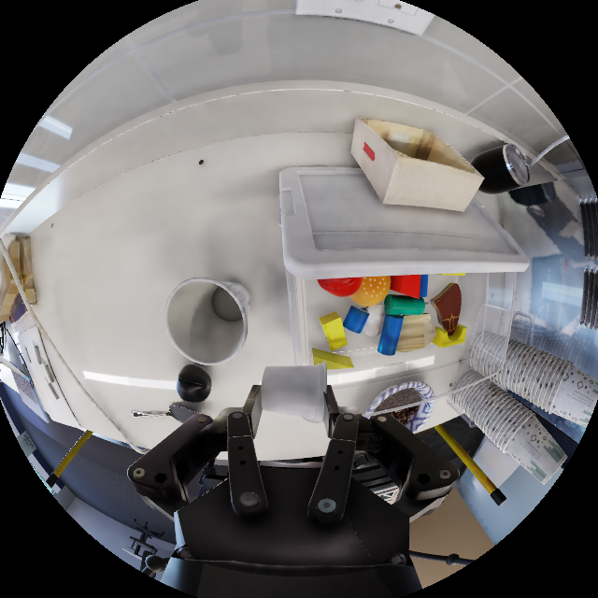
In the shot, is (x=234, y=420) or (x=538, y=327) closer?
(x=234, y=420)

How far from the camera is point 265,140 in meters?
0.27

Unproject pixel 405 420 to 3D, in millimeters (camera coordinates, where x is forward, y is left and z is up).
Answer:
(351, -212, -243)

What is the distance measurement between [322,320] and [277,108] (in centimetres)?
29.4

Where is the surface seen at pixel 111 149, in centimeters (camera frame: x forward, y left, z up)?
(17.4, 26.8, 21.3)

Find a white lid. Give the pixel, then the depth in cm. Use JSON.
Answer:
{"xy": [339, 201], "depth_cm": 21.6}

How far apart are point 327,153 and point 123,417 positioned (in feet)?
2.20

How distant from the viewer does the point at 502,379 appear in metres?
0.25

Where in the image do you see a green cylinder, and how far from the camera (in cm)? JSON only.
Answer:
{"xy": [399, 306], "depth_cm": 28.7}

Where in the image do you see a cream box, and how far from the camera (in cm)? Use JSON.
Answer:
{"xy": [400, 162], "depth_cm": 16.5}

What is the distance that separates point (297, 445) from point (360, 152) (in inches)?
20.00

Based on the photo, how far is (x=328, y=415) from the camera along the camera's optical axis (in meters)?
0.11

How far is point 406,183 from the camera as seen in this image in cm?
18.8

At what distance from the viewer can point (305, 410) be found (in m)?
0.14

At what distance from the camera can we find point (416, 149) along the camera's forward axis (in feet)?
0.85

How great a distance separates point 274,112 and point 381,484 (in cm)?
79.8

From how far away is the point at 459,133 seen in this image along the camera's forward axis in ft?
0.68

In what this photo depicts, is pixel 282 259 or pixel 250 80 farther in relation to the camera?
pixel 282 259

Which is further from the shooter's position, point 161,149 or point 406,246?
point 161,149

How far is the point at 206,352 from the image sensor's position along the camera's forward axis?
0.21 meters
